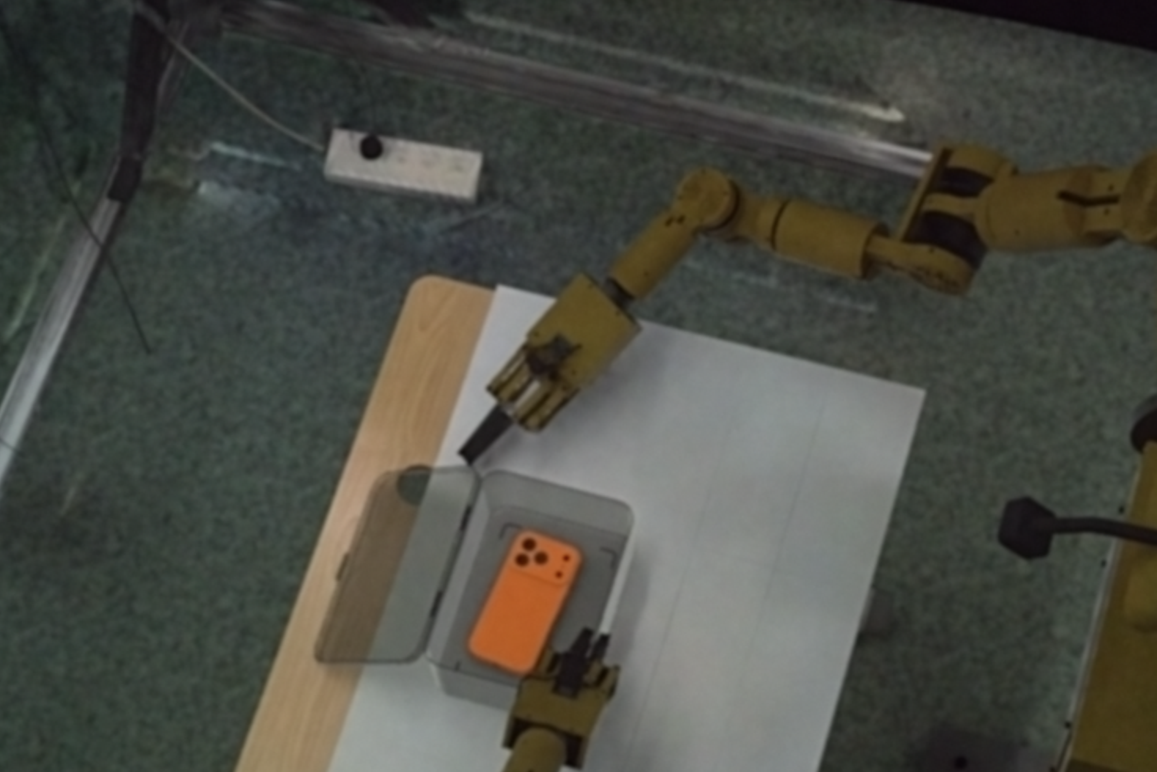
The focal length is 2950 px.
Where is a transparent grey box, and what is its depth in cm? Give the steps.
Position in the image: (411, 546)
Opposite edges: (450, 694), (507, 471)
Span in the image = sqrt((507 - 450)^2 + (694 - 471)^2) = 230 px
Physical span: about 24.6 cm
Distance from the camera = focal length * physical span / span in the image = 2950 * 24.6 / 230 = 315.5 cm
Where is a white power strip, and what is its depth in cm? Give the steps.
Position in the image: (417, 178)
Opposite edges: (328, 154), (480, 180)
Span in the image = sqrt((480 - 328)^2 + (180 - 154)^2) = 154 px
Physical span: about 21.6 cm
Distance from the camera = focal length * physical span / span in the image = 2950 * 21.6 / 154 = 413.8 cm
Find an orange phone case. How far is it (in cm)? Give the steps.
Position in the image: (508, 647)
Opposite edges: (496, 665), (553, 540)
Span in the image = sqrt((553 - 496)^2 + (665 - 540)^2) = 137 px
Physical span: about 15.3 cm
Distance from the camera = focal length * physical span / span in the image = 2950 * 15.3 / 137 = 329.5 cm
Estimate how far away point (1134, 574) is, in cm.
242.2
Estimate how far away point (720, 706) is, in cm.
313.1
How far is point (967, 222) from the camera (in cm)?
305.0
